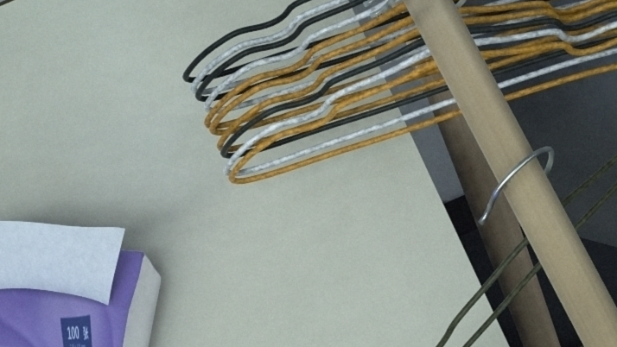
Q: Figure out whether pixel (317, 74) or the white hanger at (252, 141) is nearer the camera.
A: That's the white hanger at (252, 141).
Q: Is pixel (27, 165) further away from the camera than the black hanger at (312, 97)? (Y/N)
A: Y
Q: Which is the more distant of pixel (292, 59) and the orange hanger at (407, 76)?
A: Farther: pixel (292, 59)
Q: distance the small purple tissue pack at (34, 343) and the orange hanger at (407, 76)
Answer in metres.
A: Just about 0.33 metres.
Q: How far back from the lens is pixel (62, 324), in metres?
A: Close to 1.57 metres.
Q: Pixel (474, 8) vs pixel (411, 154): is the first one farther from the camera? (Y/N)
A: N
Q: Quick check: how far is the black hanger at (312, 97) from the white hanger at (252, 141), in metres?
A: Looks like 0.04 metres.
